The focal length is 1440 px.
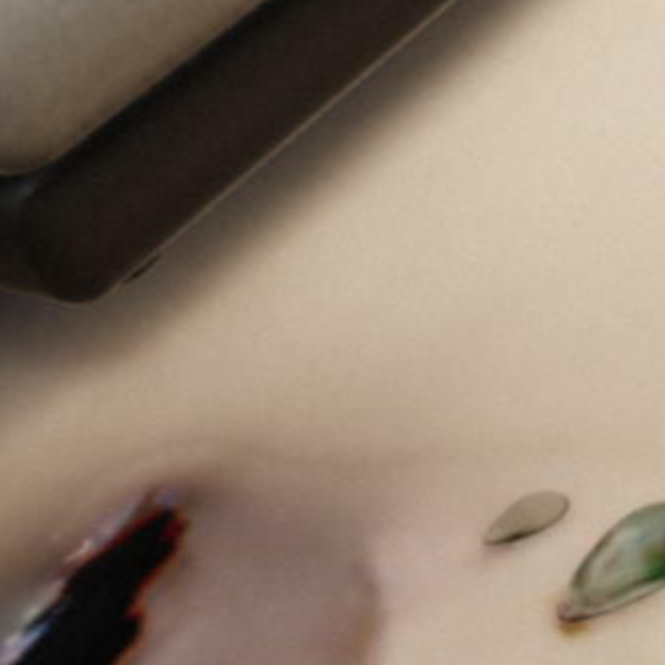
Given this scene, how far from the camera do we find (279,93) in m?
0.775

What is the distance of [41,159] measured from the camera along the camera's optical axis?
2.315ft

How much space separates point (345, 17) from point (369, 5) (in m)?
0.020

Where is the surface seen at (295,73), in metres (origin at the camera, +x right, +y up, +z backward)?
(-0.020, 0.139, -0.781)

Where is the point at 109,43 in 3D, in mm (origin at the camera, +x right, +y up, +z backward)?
(-108, 139, -706)

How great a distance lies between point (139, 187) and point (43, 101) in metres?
0.064

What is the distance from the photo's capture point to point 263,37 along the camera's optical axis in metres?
0.772

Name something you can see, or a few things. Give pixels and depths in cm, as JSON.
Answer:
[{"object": "leaf", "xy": [647, 541], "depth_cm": 49.8}]

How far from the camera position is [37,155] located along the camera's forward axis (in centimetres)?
70.1

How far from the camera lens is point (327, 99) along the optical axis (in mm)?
804

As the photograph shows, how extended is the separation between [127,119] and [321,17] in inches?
5.16

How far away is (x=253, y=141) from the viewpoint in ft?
2.517

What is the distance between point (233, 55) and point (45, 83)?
0.117 meters

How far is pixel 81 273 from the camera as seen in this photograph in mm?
707

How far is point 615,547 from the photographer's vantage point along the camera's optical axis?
0.502 metres
